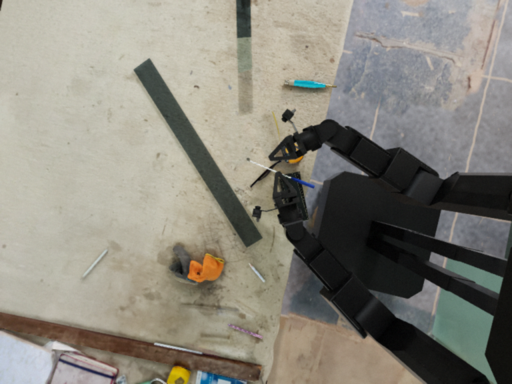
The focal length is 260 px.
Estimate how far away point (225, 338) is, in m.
0.903
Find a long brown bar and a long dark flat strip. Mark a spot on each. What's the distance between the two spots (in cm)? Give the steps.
Long brown bar: at (182, 357), depth: about 89.6 cm
Long dark flat strip: at (209, 168), depth: about 90.0 cm
Difference in the image plane: about 65.2 cm
Depth difference = 90.0 - 89.6 = 0.4 cm
Straight-line distance = sqrt(difference in the image plane^2 + depth difference^2) = sqrt(65.2^2 + 0.4^2) = 65.2 cm
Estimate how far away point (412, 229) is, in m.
1.420
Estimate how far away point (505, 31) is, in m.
1.632
